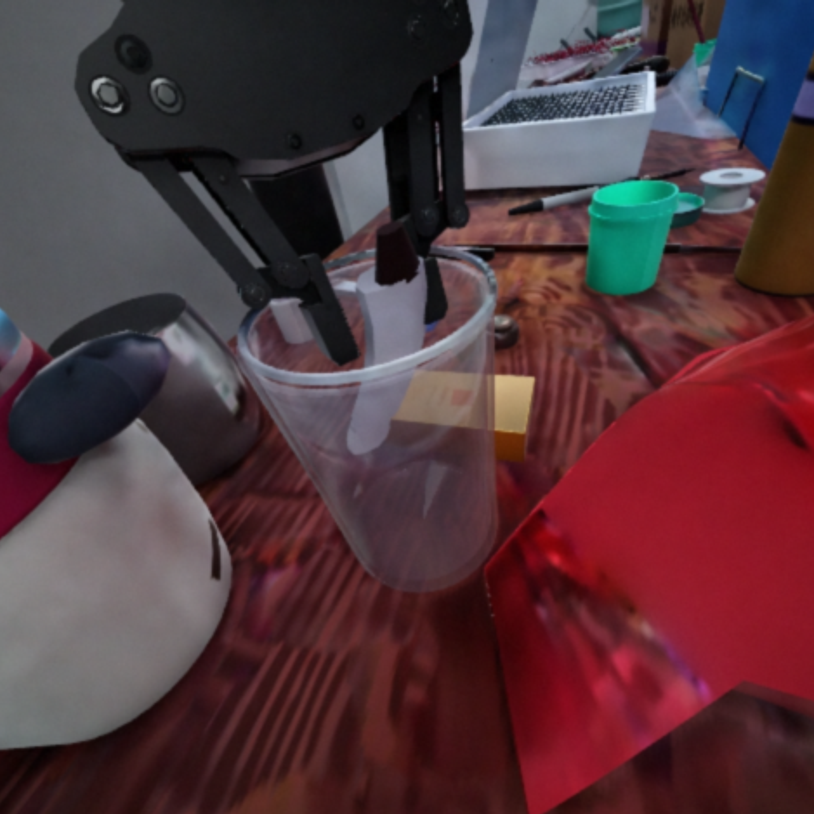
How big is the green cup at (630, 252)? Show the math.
Real size ~ 9.3 cm
Endpoints: (629, 294), (634, 180)
Size in pixels = sqrt((634 - 629)**2 + (294 - 180)**2) = 114 px
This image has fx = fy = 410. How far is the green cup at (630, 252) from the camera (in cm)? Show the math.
Distance = focal length * real size / size in pixels = 410 * 9.3 / 114 = 33.4 cm
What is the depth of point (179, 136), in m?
0.085
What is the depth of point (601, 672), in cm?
13.9
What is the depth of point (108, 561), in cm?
13.5
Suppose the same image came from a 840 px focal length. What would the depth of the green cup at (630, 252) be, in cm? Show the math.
Distance = focal length * real size / size in pixels = 840 * 9.3 / 114 = 68.5 cm
